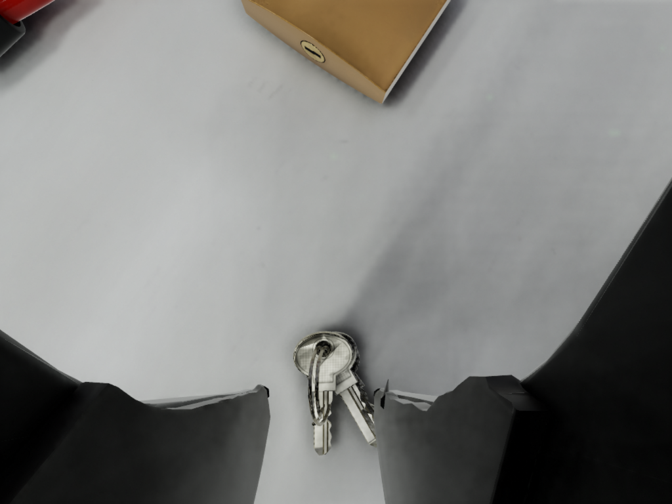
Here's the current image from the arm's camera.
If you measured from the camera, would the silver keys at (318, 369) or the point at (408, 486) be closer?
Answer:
point at (408, 486)
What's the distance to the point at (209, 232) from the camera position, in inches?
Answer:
5.5
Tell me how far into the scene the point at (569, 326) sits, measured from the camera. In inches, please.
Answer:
5.6
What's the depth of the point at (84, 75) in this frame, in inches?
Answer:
5.5
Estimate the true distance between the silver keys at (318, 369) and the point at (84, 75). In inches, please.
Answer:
5.2
